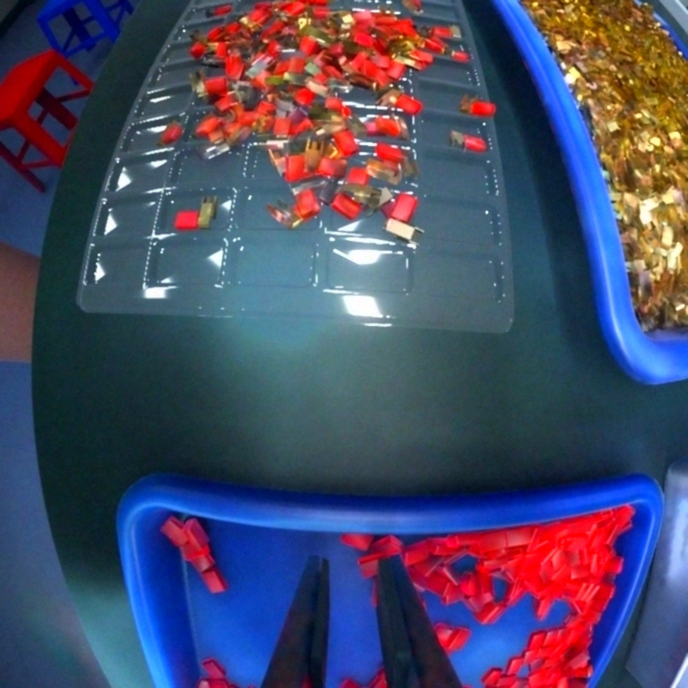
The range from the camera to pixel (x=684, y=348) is 4.1 inches.
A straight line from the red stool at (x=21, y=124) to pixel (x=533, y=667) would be 53.6 inches long.
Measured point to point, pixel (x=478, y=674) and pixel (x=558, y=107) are 11.2 inches apart.
